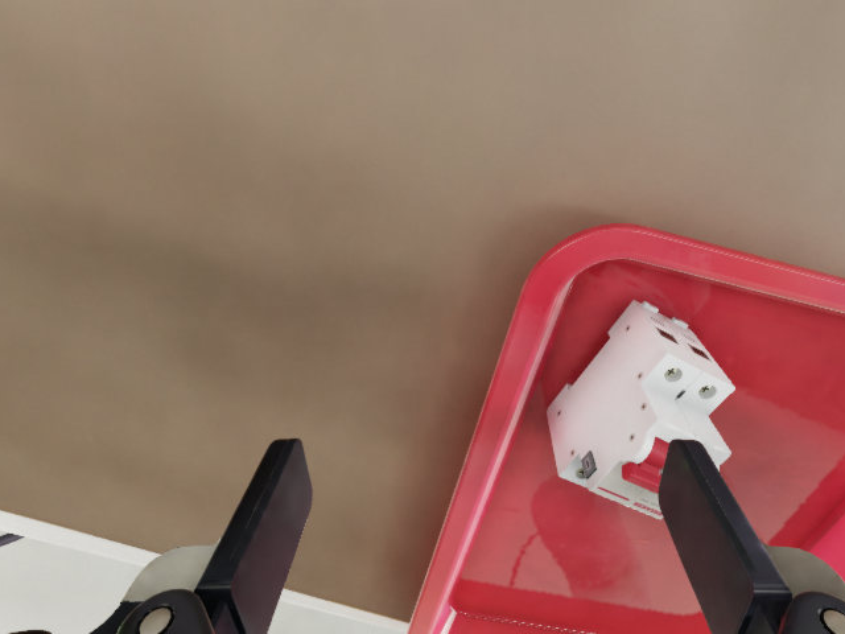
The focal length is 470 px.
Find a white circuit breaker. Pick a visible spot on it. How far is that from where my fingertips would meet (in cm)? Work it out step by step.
Where the fingertips would meet: pixel (477, 430), depth ~ 12.8 cm
White circuit breaker: pixel (613, 445), depth ~ 18.9 cm
Ahead = object depth - fingertip depth = 18.9 - 12.8 = 6.1 cm
Right of the fingertips ~ 5.5 cm
Down from the fingertips ~ 2.1 cm
Straight-line distance = sqrt(ahead**2 + right**2 + down**2) = sqrt(6.1**2 + 5.5**2 + 2.1**2) = 8.5 cm
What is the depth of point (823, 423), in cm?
25.9
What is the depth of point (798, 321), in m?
0.228
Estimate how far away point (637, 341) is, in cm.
20.6
